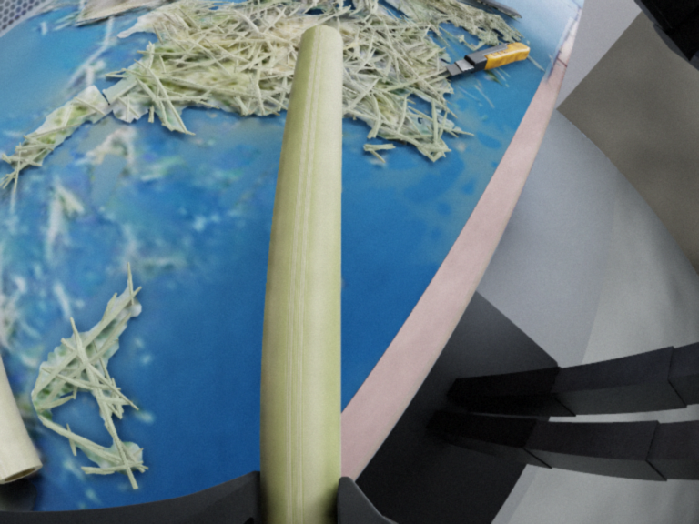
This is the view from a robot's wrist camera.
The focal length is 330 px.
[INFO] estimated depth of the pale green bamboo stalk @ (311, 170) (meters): 0.097
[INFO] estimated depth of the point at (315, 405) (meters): 0.074
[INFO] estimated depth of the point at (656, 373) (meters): 0.249
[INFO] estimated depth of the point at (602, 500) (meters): 0.913
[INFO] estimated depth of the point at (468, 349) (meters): 0.789
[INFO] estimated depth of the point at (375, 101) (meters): 0.209
